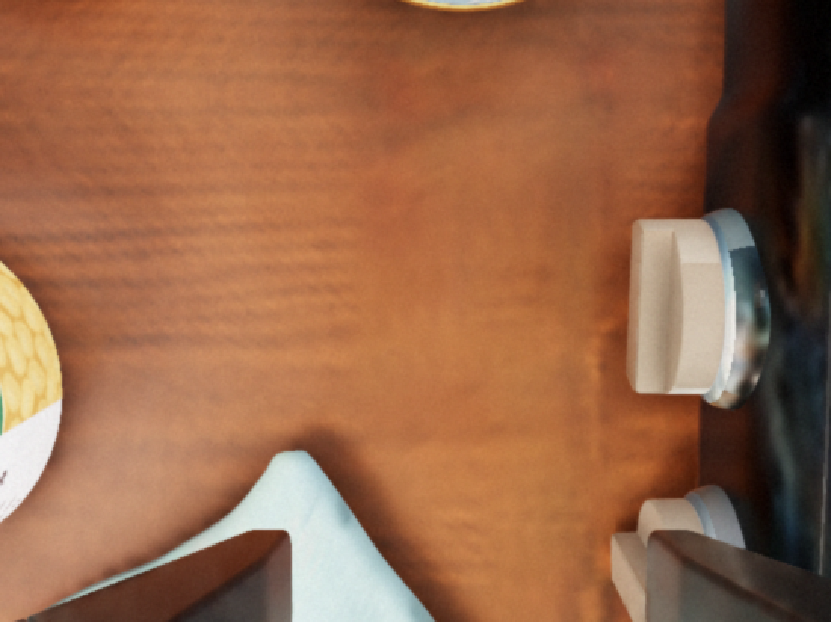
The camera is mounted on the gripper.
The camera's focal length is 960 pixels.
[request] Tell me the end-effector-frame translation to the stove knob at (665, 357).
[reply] right by 3.4 cm, up by 1.2 cm, forward by 6.1 cm
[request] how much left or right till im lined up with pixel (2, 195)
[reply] left by 8.3 cm
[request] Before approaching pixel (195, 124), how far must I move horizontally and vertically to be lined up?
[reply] left by 4.7 cm, up by 5.1 cm
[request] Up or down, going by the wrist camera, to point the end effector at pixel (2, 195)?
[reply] up
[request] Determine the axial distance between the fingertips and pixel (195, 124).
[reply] 8.2 cm
